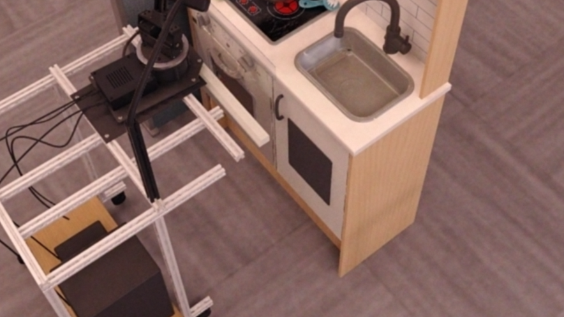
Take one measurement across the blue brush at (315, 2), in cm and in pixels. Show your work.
Real span ≈ 9.8 cm
Edges: (298, 2), (339, 2)
Span in pixels = 339 - 298 = 41 px
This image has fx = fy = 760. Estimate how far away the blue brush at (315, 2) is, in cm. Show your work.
Depth = focal length * real span / span in pixels = 760 * 9.8 / 41 = 181.7 cm
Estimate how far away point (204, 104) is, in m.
2.298
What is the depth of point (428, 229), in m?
2.146
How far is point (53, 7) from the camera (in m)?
2.747
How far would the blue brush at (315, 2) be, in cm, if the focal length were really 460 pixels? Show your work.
Depth = focal length * real span / span in pixels = 460 * 9.8 / 41 = 110.0 cm
